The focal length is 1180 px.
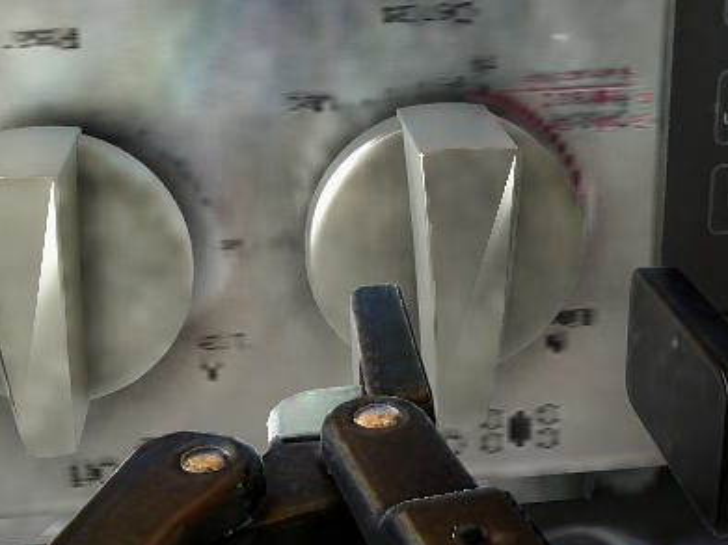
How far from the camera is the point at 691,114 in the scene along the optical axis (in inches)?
9.02

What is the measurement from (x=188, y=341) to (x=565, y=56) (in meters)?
0.091

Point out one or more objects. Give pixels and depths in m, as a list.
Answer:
- range knob (470, 173): 0.188 m

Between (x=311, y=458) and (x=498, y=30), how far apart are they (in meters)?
0.111

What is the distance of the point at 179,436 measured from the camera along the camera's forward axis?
0.124 m

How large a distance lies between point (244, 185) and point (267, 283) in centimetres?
2.1

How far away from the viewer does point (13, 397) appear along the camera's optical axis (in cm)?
19.5

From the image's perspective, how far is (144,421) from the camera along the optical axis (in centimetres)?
23.8

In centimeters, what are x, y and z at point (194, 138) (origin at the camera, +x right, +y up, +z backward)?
(-3.1, 2.5, -21.6)

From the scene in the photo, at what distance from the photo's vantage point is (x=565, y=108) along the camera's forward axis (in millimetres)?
222

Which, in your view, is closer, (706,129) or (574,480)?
(706,129)

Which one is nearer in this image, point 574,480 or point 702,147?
point 702,147

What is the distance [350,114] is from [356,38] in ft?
0.047

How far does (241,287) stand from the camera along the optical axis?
229 millimetres

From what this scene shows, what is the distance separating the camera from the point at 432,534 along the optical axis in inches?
3.92

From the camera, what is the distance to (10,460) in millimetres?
238

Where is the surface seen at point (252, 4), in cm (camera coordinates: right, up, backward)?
(-2.0, 4.8, -20.8)
